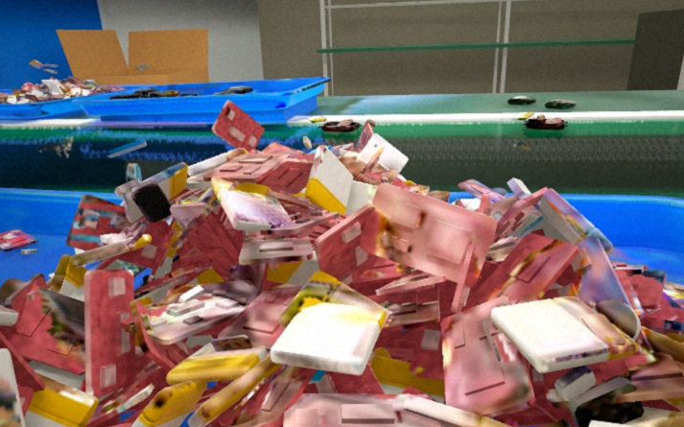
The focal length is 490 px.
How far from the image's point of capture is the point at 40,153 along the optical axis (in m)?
0.54

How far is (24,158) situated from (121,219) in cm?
45.6

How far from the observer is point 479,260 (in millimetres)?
111

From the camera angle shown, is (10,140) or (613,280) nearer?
(613,280)

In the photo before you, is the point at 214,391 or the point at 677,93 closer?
the point at 214,391

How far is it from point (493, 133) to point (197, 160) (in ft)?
1.08

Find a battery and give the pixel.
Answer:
[349,340]

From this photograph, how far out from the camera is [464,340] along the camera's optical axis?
0.342 ft

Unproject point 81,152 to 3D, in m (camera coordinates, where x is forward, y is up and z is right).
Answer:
(0.541, 0.068, -0.290)

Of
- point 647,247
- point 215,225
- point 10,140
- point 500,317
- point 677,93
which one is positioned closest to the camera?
point 500,317

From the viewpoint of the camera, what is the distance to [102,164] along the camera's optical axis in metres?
0.48

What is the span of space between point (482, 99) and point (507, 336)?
2.737ft

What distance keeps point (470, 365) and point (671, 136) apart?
21.30 inches

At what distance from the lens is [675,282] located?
0.20 metres

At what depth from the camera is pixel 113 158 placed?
0.50 metres

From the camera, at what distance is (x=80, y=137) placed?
2.050 feet

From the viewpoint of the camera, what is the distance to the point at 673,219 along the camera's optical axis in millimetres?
234

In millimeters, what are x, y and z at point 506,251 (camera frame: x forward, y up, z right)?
(137, -11, 46)
